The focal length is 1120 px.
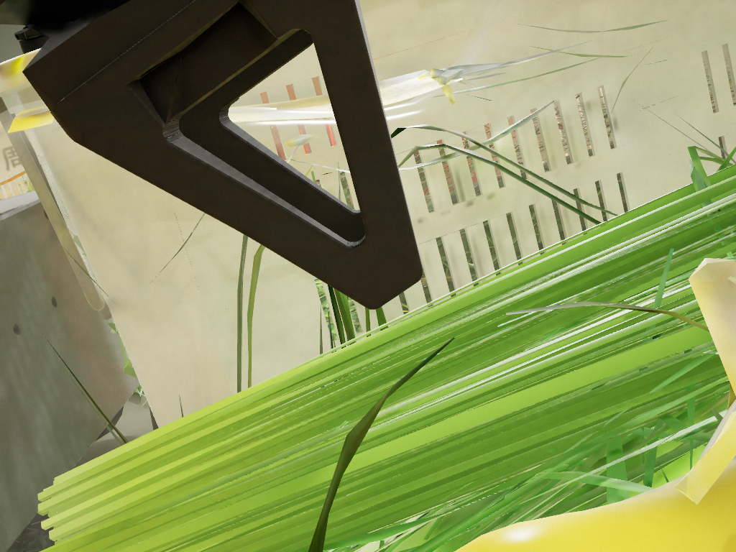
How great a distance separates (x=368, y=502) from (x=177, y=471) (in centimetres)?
10.5

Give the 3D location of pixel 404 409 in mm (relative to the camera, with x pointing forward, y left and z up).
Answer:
(301, -10, -36)

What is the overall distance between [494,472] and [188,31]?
130mm

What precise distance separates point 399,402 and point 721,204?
0.396ft

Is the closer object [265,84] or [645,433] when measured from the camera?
[645,433]

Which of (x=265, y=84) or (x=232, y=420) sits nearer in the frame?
(x=232, y=420)

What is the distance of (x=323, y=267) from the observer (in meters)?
0.244

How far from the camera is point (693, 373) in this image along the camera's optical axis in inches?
10.45

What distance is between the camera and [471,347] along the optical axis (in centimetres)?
35.2

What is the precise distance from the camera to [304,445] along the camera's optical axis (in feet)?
0.983

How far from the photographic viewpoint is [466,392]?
0.283m

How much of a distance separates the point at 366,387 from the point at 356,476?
8.4 centimetres

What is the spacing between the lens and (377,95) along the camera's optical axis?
0.230 metres

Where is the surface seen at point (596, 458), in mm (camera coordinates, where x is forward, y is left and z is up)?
(284, -58, -46)

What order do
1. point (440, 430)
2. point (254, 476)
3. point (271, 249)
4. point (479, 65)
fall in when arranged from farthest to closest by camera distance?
point (479, 65), point (254, 476), point (440, 430), point (271, 249)

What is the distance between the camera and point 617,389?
0.274m

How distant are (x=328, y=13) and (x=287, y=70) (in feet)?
0.990

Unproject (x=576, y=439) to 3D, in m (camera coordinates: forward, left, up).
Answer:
(0.280, -0.052, -0.041)

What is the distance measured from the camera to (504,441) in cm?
27.4

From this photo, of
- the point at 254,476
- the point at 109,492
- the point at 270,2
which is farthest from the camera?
the point at 109,492

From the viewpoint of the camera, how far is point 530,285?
0.364 m

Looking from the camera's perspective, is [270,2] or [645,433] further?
[645,433]

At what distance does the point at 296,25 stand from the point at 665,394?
12.2 centimetres
